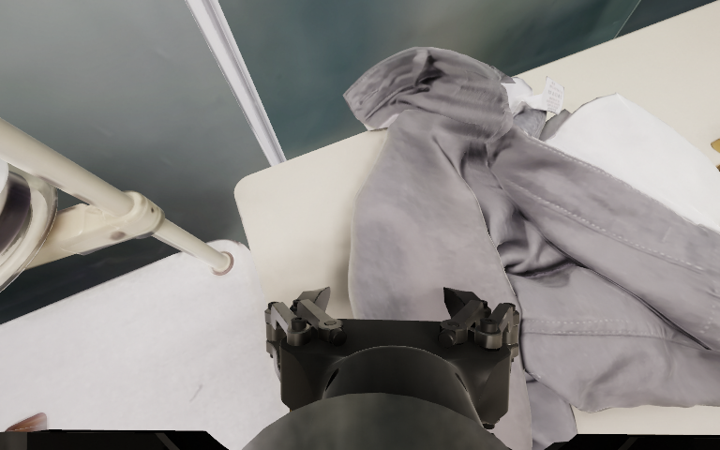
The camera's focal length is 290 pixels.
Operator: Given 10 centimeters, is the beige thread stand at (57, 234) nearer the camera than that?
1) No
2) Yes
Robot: 1
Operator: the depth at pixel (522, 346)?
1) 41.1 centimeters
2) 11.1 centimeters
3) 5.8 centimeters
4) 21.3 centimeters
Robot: 4
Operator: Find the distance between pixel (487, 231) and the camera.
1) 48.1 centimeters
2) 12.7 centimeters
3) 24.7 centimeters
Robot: 3
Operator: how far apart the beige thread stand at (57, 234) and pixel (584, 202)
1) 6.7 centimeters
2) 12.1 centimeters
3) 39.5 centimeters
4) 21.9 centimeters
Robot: 3
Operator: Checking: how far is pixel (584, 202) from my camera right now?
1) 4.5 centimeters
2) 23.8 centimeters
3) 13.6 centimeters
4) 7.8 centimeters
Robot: 2
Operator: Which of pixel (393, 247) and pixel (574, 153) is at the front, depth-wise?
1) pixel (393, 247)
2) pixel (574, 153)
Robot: 1
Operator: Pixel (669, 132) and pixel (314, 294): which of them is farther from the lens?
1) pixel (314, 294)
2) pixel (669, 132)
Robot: 2
